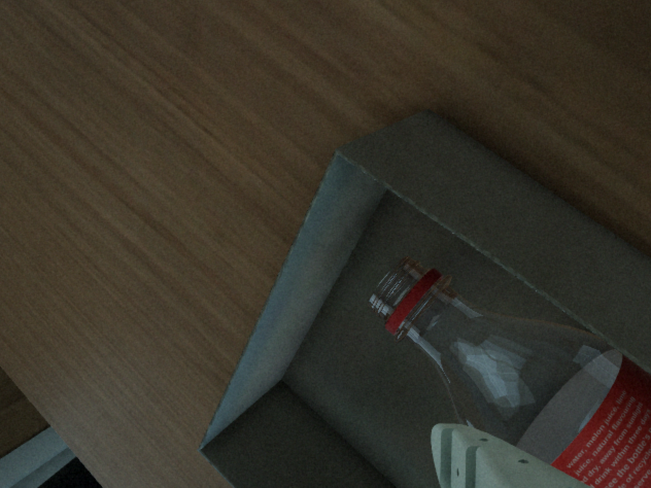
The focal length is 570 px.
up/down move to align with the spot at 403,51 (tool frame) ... up by 0.10 m
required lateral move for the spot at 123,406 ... left
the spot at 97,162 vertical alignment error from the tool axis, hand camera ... up by 0.07 m
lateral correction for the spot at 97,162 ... left
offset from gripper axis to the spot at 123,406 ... left by 0.17 m and down by 0.13 m
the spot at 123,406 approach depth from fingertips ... 0.34 m
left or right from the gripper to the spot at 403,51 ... right
